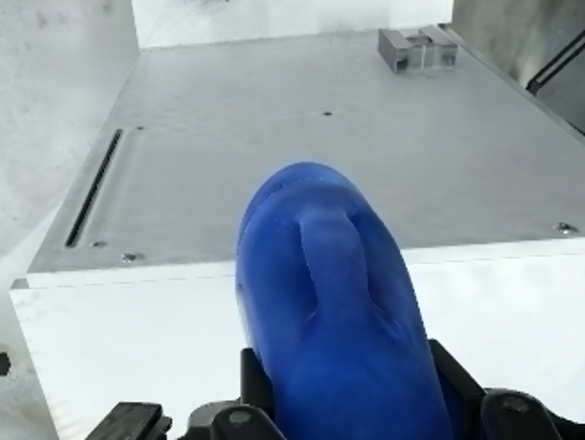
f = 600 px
If I drew a straight line from the point at (165, 69) to the blue bottle near (329, 388), how long would it be, in inches? No need to be exact. Return JSON.
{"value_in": 18}
Pick the farther one: the point at (462, 430) or the point at (218, 169). Return JSON.
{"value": "point at (218, 169)"}
Depth-wise, the point at (130, 390) or the blue bottle near (329, 388): which comes first? Return JSON.
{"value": "blue bottle near (329, 388)"}
